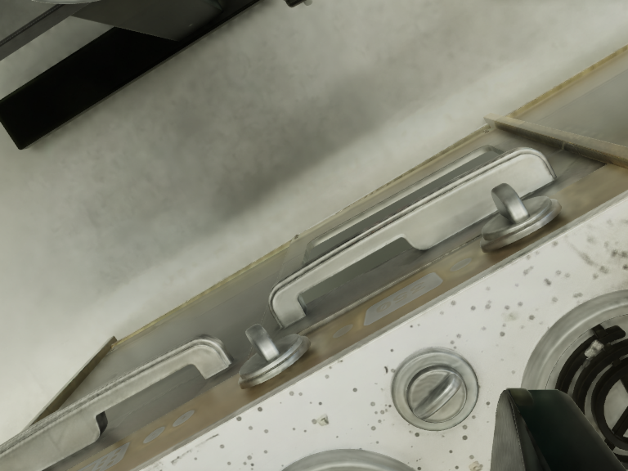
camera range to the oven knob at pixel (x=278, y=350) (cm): 48.5
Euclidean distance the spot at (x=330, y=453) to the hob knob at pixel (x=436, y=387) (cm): 8.1
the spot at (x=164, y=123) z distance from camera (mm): 989
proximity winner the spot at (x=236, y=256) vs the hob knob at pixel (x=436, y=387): hob knob at pixel (x=436, y=387)
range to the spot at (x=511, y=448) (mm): 64
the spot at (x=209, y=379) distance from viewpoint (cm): 59.7
